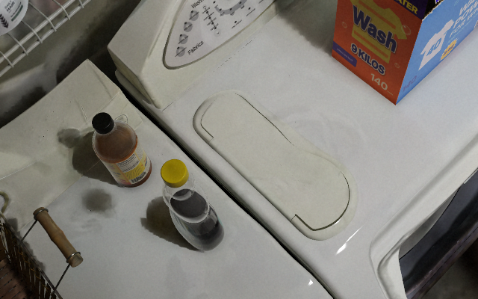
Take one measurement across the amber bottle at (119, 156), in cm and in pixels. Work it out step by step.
Physical span ≈ 6.5 cm
Opposite edges: (105, 165), (141, 144)
Apparent span = √((141 − 105)² + (165 − 144)²) = 42 px
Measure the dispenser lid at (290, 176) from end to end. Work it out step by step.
Physical span ≈ 30.0 cm
Opposite edges: (203, 113), (341, 214)
Apparent span = √((341 − 203)² + (214 − 113)²) = 171 px
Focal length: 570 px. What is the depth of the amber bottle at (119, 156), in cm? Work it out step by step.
Depth = focal length × physical span ÷ apparent span = 570 × 6.5 ÷ 42 = 88.2 cm
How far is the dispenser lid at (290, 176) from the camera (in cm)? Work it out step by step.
Depth = focal length × physical span ÷ apparent span = 570 × 30.0 ÷ 171 = 100.0 cm
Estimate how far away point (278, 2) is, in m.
1.093
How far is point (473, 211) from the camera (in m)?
1.385
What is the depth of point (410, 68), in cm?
91.5
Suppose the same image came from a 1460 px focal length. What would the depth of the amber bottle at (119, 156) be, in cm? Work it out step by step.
Depth = focal length × physical span ÷ apparent span = 1460 × 6.5 ÷ 42 = 226.0 cm
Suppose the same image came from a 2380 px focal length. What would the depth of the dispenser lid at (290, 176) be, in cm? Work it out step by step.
Depth = focal length × physical span ÷ apparent span = 2380 × 30.0 ÷ 171 = 417.5 cm
